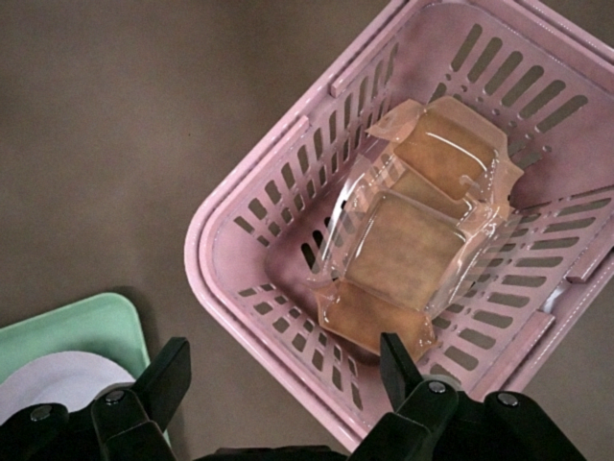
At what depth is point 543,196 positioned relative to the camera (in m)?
0.288

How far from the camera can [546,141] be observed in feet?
0.865

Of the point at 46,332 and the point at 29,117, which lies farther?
the point at 29,117

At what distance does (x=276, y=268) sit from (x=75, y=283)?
22.0 cm

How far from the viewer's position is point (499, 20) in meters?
0.218

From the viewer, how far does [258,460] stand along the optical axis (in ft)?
0.263

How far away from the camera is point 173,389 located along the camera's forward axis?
0.417 feet

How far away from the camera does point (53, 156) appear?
0.380 m

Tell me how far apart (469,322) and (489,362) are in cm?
5.4

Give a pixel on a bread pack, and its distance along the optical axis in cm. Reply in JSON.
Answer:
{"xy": [460, 157], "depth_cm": 24.7}

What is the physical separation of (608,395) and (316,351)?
0.899 feet

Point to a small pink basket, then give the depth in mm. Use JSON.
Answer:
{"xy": [210, 254], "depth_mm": 201}

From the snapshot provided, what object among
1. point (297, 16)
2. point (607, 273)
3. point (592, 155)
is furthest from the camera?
point (297, 16)

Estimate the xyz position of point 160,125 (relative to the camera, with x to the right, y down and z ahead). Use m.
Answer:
(-0.168, -0.120, 0.377)

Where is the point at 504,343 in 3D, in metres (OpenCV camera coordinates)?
(0.113, 0.065, 0.189)

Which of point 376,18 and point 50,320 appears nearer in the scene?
point 376,18

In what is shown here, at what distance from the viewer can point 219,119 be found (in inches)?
14.71

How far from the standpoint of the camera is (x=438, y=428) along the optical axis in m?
0.087

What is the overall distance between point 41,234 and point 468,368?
471mm
